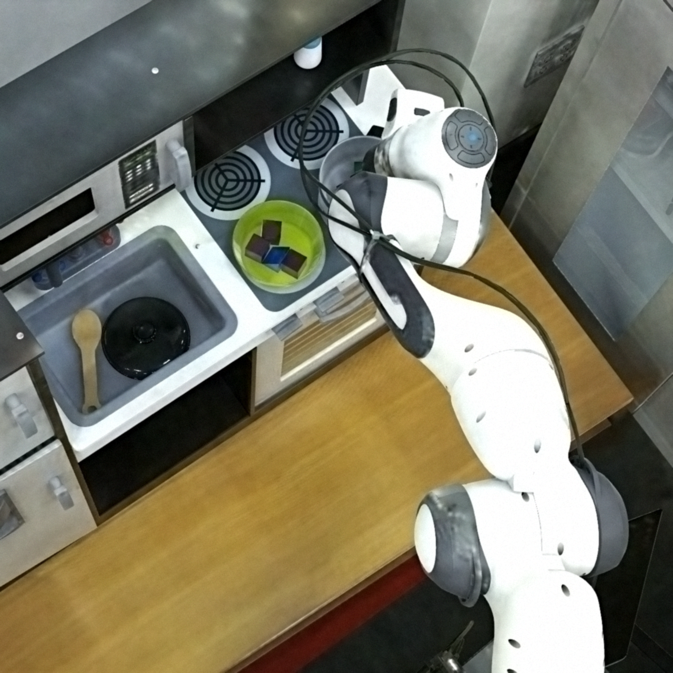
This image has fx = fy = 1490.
Are the camera and the wooden utensil near x=88, y=330 less than 1 metre apart? (yes/no) no
Which would the camera see as farther away: the point at x=423, y=133 or the purple-brown block near x=295, y=268? The purple-brown block near x=295, y=268 is further away.
ok so the point at x=533, y=399 and the point at x=52, y=532, which one is further away from the camera in this shot The point at x=52, y=532.
Let me know the depth of the point at x=489, y=590. The camera is 1.46 metres from the point at x=489, y=590.
Camera-to-point at x=40, y=417 range? About 1.73 metres.
